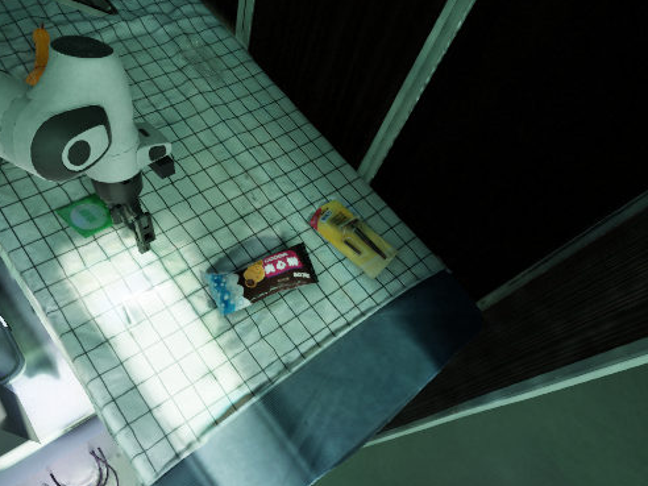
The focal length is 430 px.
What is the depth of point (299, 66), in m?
1.101
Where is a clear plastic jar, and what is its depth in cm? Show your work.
Pixel: (202, 59)
Edges: (185, 41), (223, 82)
Apparent size = √((223 - 185)² + (82 - 41)²) = 56 px
Physical size ≈ 12.7 cm
Distance from the camera = focal length · physical size / apparent size = 430 · 12.7 / 56 = 97.5 cm
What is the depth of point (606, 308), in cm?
67.4
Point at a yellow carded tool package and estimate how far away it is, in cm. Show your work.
Pixel: (357, 232)
Edges: (321, 206), (387, 265)
Apparent size = √((387 - 321)² + (265 - 206)²) = 89 px
Physical size ≈ 18.9 cm
Distance from the camera = focal length · physical size / apparent size = 430 · 18.9 / 89 = 91.3 cm
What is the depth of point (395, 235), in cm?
94.2
